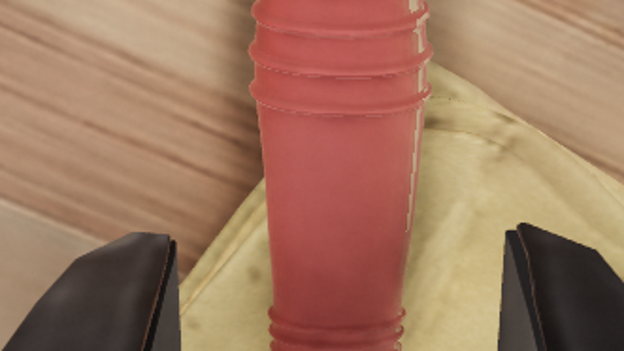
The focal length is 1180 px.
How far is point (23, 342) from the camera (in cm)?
12.3
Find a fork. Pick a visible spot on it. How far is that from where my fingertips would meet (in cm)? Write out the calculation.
Where the fingertips would meet: at (339, 294), depth ≈ 14.9 cm
Fork: at (351, 140), depth ≈ 15.4 cm
Forward = object depth - fingertip depth = 15.4 - 14.9 = 0.5 cm
Right of the fingertips ≈ 0.2 cm
Down from the fingertips ≈ -1.9 cm
Straight-line distance = √(forward² + right² + down²) = √(0.5² + 0.2² + (-1.9)²) = 2.0 cm
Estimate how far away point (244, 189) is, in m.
0.174
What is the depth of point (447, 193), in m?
0.167
